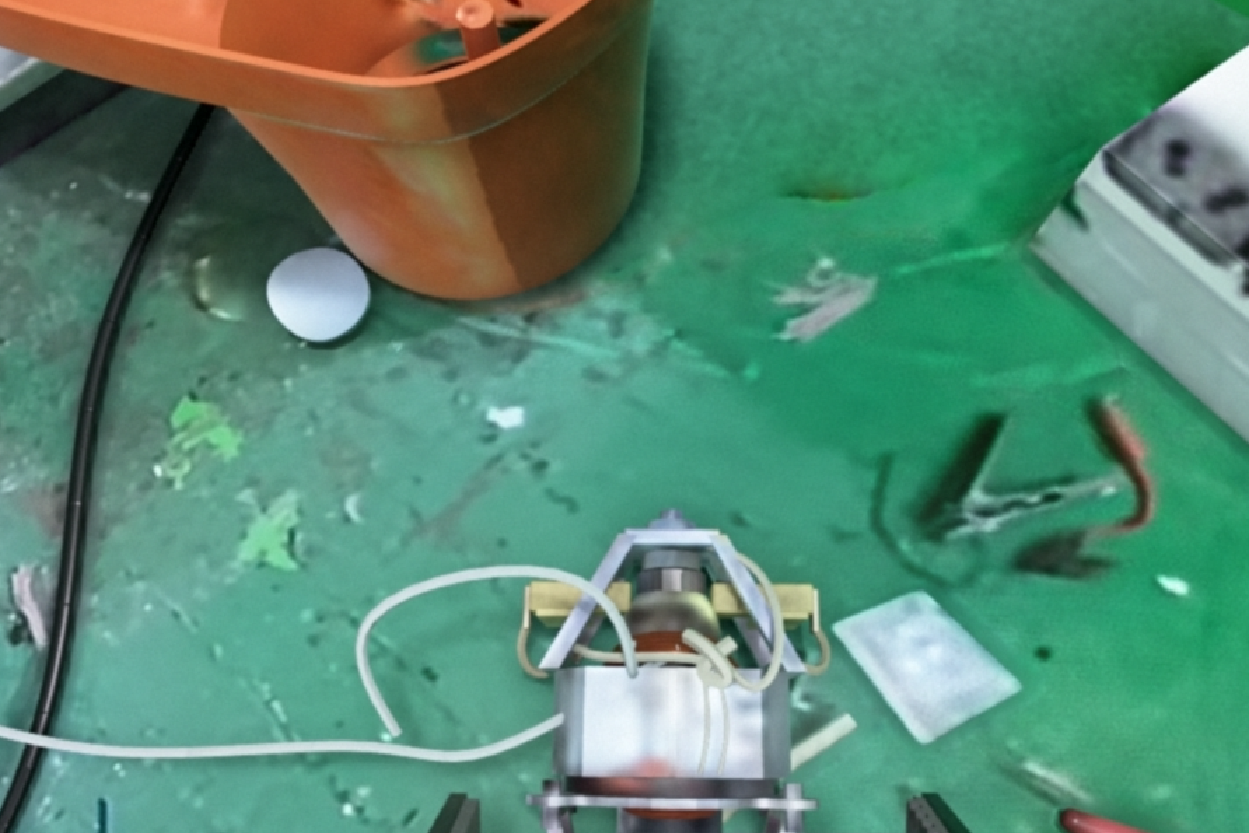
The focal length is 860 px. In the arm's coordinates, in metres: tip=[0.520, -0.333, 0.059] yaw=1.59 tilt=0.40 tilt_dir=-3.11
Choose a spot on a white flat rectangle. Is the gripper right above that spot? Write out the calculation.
White flat rectangle: at (903, 671)
Where the gripper would land: (685, 807)
Gap right in the picture ≈ 0.080 m
Gap up in the picture ≈ 0.040 m
Picture right, in the arm's axes = (cos(yaw), sin(yaw)) = (cos(1.59), sin(1.59)) = (-0.019, 1.000)
Picture up, in the arm's axes = (-sin(yaw), cos(yaw)) = (-1.000, -0.019)
Move = gap right × picture right + gap up × picture up = 0.080 × (-0.019, 1.000) + 0.040 × (-1.000, -0.019) = (-0.042, 0.079) m
Goal = tip + move = (0.520, -0.333) + (-0.042, 0.079) = (0.478, -0.254) m
Length of the move = √((-0.042)² + 0.079²) = 0.089 m
Lined up (within 0.02 m)? 0.089 ≥ 0.02, so no
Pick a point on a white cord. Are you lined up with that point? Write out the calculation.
White cord: at (520, 739)
Where the gripper would land: (685, 807)
Gap right in the picture ≈ -0.047 m
Gap up in the picture ≈ 0.018 m
Picture right, in the arm's axes = (cos(yaw), sin(yaw)) = (cos(1.59), sin(1.59)) = (-0.019, 1.000)
Picture up, in the arm's axes = (-sin(yaw), cos(yaw)) = (-1.000, -0.019)
Move = gap right × picture right + gap up × picture up = -0.047 × (-0.019, 1.000) + 0.018 × (-1.000, -0.019) = (-0.017, -0.047) m
Goal = tip + move = (0.520, -0.333) + (-0.017, -0.047) = (0.503, -0.380) m
Length of the move = √((-0.017)² + (-0.047)²) = 0.050 m
Lined up (within 0.02 m)? 0.050 ≥ 0.02, so no
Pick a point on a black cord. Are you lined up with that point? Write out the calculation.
Black cord: at (191, 133)
Where the gripper would land: (685, 807)
Gap right in the picture ≈ -0.196 m
Gap up in the picture ≈ 0.260 m
Picture right, in the arm's axes = (cos(yaw), sin(yaw)) = (cos(1.59), sin(1.59)) = (-0.019, 1.000)
Picture up, in the arm's axes = (-sin(yaw), cos(yaw)) = (-1.000, -0.019)
Move = gap right × picture right + gap up × picture up = -0.196 × (-0.019, 1.000) + 0.260 × (-1.000, -0.019) = (-0.256, -0.201) m
Goal = tip + move = (0.520, -0.333) + (-0.256, -0.201) = (0.264, -0.534) m
Length of the move = √((-0.256)² + (-0.201)²) = 0.325 m
Lined up (within 0.02 m)? 0.325 ≥ 0.02, so no
